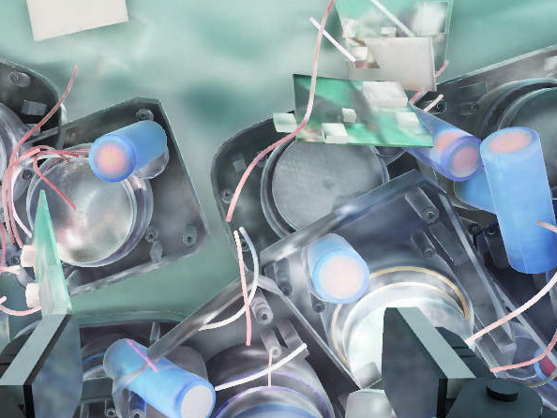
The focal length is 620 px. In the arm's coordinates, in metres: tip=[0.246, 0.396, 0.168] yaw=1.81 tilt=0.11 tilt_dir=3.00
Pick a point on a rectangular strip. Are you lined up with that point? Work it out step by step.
Rectangular strip: at (107, 7)
Going straight down, the gripper lands at: (209, 218)
Offset right in the picture ≈ -0.052 m
Offset up in the picture ≈ 0.117 m
Picture right, in the arm's axes = (cos(yaw), sin(yaw)) = (cos(1.81), sin(1.81)) = (-0.237, 0.972)
Picture up, in the arm's axes = (-sin(yaw), cos(yaw)) = (-0.972, -0.237)
Move = offset right × picture right + offset up × picture up = -0.052 × (-0.237, 0.972) + 0.117 × (-0.972, -0.237) = (-0.101, -0.078) m
New position = tip + move = (0.246, 0.396) + (-0.101, -0.078) = (0.145, 0.318) m
Length of the move = √((-0.101)² + (-0.078)²) = 0.128 m
Lined up (within 0.02 m)? 0.128 ≥ 0.02, so no
